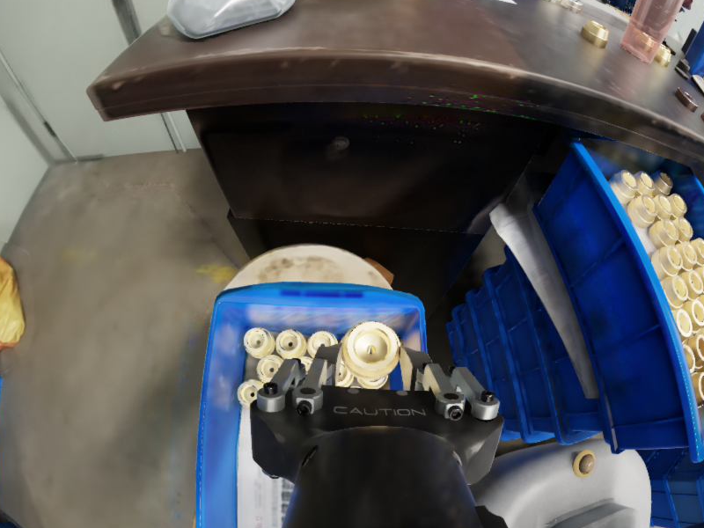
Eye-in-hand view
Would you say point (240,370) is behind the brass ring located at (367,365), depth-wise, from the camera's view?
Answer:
yep
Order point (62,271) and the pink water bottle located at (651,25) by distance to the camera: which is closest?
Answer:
That's the pink water bottle located at (651,25).
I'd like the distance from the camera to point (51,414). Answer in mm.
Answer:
685 millimeters or so.
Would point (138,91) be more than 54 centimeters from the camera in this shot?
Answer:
nope
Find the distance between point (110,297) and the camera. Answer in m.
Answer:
Somewhere near 0.890 meters.
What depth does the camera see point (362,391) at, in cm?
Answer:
It's about 12.7 centimeters away.
